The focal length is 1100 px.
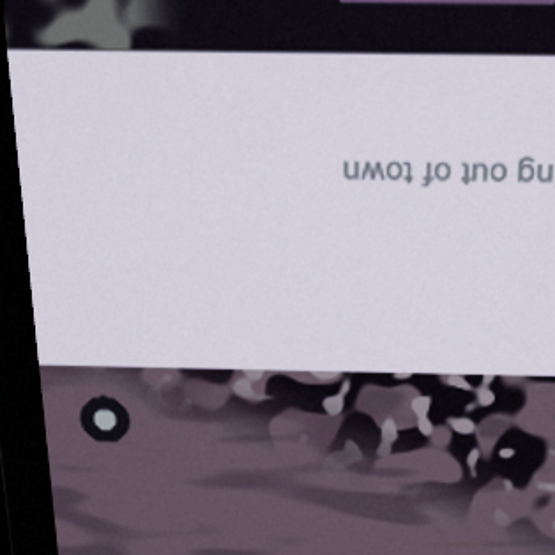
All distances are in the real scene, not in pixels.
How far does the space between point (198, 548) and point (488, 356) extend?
3.2 cm

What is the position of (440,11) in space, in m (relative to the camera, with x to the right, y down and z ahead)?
(0.012, -0.020, 0.082)

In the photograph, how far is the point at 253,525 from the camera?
9.9cm

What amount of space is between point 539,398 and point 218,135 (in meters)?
0.035

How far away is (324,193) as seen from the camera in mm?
88

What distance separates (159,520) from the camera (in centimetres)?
10.0

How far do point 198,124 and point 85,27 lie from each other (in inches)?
0.44

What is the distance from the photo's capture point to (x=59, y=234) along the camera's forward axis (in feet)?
0.301

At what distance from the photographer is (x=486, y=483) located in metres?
0.095

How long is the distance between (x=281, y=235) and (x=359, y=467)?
2.2 centimetres

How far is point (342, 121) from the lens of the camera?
0.086 meters

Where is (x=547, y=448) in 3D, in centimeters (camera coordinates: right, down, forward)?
(2.3, 1.5, 9.3)

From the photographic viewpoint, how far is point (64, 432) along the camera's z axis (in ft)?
0.322

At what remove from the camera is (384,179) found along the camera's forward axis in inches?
3.42

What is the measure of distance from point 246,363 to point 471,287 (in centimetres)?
2.0

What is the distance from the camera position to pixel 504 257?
0.088m

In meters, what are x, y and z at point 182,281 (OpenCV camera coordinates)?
(-0.008, 0.000, 0.092)
